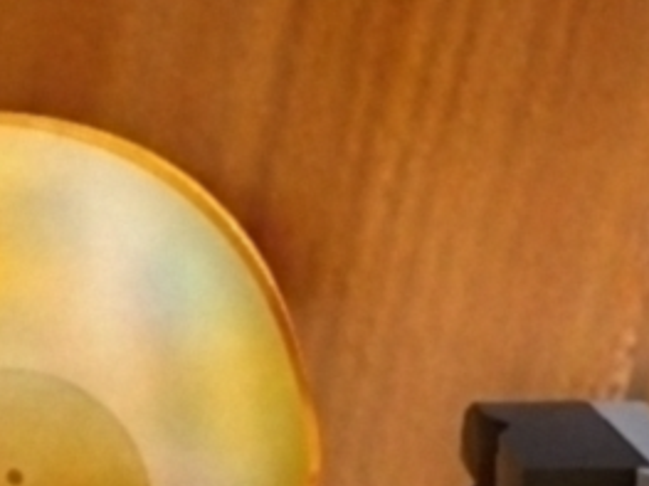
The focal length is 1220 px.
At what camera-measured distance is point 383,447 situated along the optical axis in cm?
14.3

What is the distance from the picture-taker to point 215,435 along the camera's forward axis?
0.311 ft

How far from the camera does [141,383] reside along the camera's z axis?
9.4 centimetres

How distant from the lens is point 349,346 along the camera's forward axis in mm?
138

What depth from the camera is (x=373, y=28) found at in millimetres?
130

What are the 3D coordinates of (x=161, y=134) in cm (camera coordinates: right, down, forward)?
(-1.7, -1.1, 12.5)

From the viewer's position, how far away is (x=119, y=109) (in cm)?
12.3

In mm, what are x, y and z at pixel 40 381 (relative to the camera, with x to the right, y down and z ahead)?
(-22, 11, 95)

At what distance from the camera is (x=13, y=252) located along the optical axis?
9.3 cm

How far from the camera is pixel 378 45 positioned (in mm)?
131

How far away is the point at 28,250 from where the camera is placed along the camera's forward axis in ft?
0.304

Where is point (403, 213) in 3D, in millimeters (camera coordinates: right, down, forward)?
(8, -3, 137)
